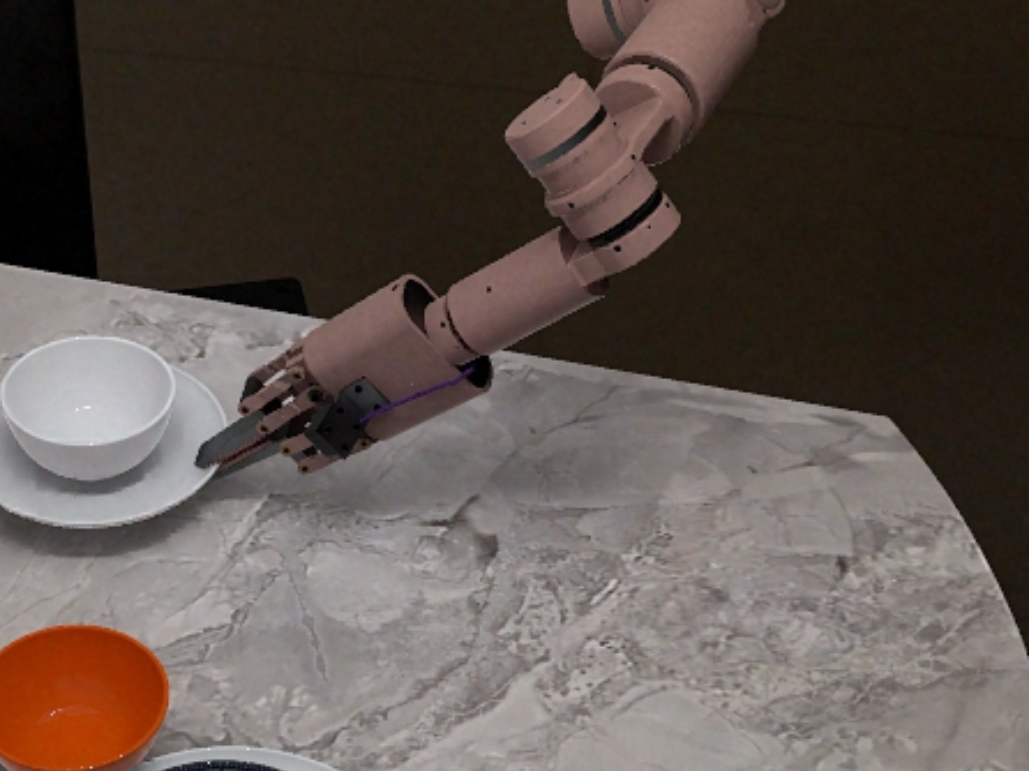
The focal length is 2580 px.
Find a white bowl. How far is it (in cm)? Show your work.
Pixel: (98, 382)
Edge pixels: (2, 407), (173, 407)
Apparent size = 173 - 2 = 171 px
Real size ≈ 11.2 cm
Distance = focal length · real size / apparent size = 2580 · 11.2 / 171 = 169.0 cm
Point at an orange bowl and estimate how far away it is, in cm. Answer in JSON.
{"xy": [58, 695], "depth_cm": 155.1}
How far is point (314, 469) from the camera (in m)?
1.646
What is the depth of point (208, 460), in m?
1.666
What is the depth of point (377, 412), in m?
1.584
